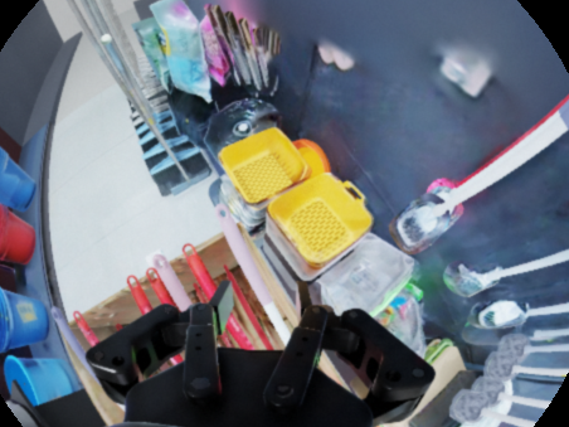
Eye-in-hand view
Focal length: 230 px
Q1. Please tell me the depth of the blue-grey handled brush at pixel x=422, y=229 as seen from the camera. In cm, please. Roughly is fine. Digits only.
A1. 34

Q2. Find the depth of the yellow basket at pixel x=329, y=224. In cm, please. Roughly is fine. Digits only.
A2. 61

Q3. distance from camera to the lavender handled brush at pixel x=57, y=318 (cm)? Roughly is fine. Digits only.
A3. 20

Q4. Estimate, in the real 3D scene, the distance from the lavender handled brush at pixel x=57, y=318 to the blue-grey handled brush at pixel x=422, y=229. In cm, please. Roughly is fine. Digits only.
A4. 65

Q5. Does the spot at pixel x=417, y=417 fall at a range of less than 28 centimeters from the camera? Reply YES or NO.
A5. NO

